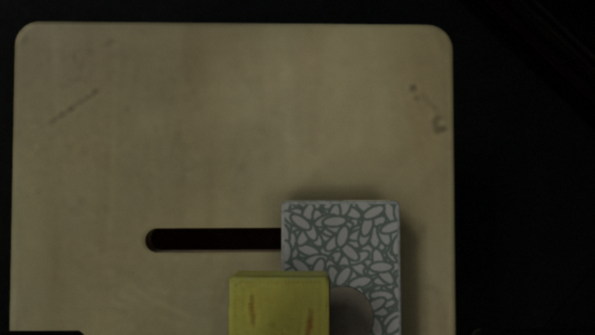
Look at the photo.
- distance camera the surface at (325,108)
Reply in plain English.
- Its depth is about 0.200 m.
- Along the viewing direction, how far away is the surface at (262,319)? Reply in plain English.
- Looks like 0.144 m.
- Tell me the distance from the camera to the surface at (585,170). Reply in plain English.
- Its depth is about 0.315 m.
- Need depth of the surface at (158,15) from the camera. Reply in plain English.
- I'd say 0.311 m.
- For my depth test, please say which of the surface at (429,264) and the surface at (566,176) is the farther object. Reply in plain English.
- The surface at (566,176) is the farther one.
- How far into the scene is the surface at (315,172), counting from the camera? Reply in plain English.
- Its depth is about 0.199 m.
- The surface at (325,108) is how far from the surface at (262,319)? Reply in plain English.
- Roughly 0.083 m in a straight line.
